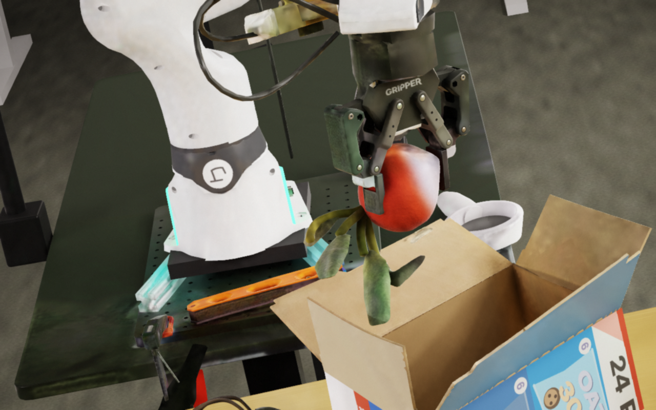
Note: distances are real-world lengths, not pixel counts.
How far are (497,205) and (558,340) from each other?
0.81 metres

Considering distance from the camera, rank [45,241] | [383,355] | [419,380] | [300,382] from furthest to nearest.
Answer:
[45,241] > [300,382] > [419,380] > [383,355]

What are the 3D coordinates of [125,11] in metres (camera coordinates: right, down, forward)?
(-0.230, -0.220, 2.358)

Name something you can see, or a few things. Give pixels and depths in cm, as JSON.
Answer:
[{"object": "radish", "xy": [416, 167], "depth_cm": 179.1}]

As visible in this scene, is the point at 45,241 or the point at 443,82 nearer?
the point at 443,82

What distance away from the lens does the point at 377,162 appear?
1764 millimetres

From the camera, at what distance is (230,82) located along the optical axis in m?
2.46

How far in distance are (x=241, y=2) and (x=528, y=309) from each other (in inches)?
27.00

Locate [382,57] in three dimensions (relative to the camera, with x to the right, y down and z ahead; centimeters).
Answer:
(4.6, -12.4, 173.0)

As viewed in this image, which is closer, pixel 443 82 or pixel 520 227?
pixel 443 82

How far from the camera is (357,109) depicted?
1.75 meters

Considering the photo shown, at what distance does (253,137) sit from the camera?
2498mm

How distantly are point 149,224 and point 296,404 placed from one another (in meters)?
0.61

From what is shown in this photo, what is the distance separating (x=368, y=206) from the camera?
5.879 ft

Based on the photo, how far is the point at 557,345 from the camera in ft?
5.80

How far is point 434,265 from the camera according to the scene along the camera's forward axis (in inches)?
76.27

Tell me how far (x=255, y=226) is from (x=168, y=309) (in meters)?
0.15

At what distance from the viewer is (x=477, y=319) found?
1930 millimetres
